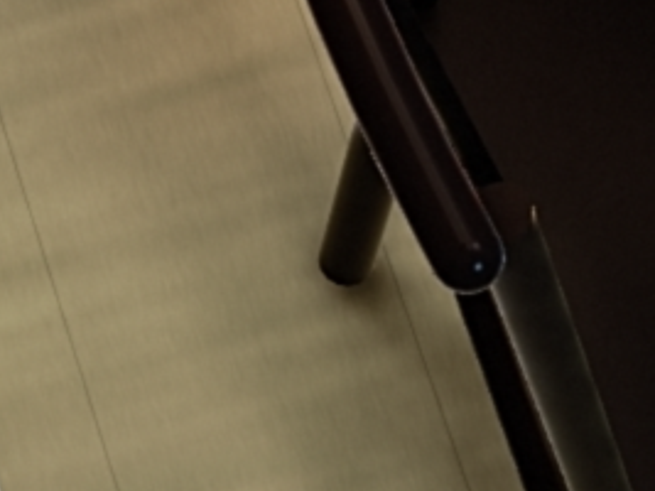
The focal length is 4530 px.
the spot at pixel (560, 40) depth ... 7 ft
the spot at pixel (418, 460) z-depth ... 8 ft
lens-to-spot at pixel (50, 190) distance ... 8 ft
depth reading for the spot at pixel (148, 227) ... 8 ft
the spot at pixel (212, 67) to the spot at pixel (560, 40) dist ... 2 ft
